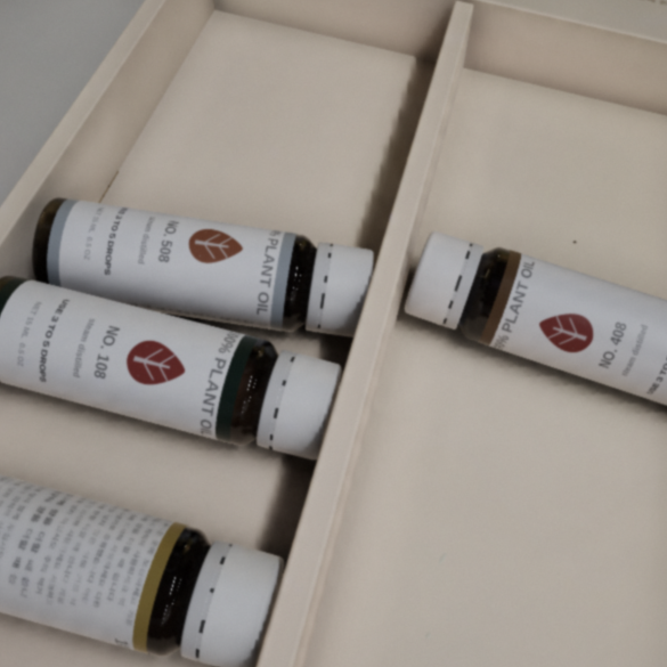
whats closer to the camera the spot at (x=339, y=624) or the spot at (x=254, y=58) spot at (x=339, y=624)
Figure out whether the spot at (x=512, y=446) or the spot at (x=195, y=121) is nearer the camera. spot at (x=512, y=446)
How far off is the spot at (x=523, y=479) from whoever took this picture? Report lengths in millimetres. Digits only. 184
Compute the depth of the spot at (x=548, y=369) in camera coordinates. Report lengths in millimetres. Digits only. 203
